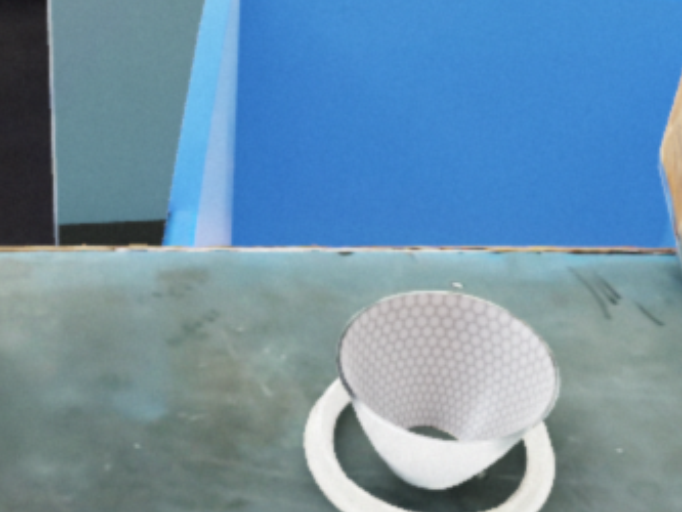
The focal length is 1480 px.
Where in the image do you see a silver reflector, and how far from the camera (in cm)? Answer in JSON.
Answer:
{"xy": [422, 338], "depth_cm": 53.1}

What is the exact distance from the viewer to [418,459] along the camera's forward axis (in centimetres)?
48.4

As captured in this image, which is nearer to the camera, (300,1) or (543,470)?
(543,470)

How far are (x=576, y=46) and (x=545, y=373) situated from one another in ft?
2.60

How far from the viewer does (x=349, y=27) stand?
124.4 cm

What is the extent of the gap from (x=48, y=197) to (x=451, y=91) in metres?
0.50

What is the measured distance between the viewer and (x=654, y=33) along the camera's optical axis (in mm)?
1249

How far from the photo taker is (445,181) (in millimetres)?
1337

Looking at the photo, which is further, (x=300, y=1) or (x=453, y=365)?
(x=300, y=1)

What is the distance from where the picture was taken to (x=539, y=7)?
1232mm

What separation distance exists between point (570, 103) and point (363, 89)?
17.9 centimetres

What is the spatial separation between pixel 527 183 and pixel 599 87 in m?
0.11

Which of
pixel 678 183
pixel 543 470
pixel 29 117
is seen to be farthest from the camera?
pixel 29 117

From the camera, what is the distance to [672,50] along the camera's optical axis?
125.9 cm

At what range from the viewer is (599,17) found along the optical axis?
1238mm

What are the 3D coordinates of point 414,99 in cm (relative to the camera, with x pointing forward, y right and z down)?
(128.5, 6.3, -13.5)

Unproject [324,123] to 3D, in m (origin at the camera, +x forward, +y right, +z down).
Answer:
(1.301, -0.014, -0.115)

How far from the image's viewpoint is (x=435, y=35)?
124.8 centimetres
